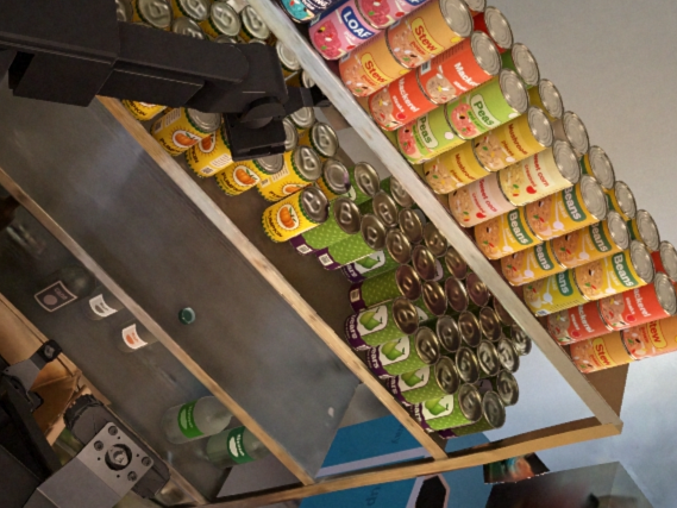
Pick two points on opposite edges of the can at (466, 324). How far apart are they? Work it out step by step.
Actual span ≈ 5.6 cm
Edge pixels: (462, 311), (474, 347)
Apparent span = √((474 - 462)² + (347 - 311)²) = 38 px
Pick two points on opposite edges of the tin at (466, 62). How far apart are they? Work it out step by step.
Actual span ≈ 9.1 cm
Edge pixels: (421, 87), (496, 47)
Apparent span = √((496 - 421)² + (87 - 47)²) = 85 px
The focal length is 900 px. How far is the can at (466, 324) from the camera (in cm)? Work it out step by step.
Depth = focal length · actual span / apparent span = 900 · 5.6 / 38 = 132.6 cm
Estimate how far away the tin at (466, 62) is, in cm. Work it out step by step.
Depth = focal length · actual span / apparent span = 900 · 9.1 / 85 = 96.4 cm
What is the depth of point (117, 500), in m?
0.69
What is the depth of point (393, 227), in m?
1.36
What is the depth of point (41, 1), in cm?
82.2
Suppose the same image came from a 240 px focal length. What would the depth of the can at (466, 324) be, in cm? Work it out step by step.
Depth = focal length · actual span / apparent span = 240 · 5.6 / 38 = 35.4 cm
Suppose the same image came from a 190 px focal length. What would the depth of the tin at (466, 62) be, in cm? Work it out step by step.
Depth = focal length · actual span / apparent span = 190 · 9.1 / 85 = 20.3 cm
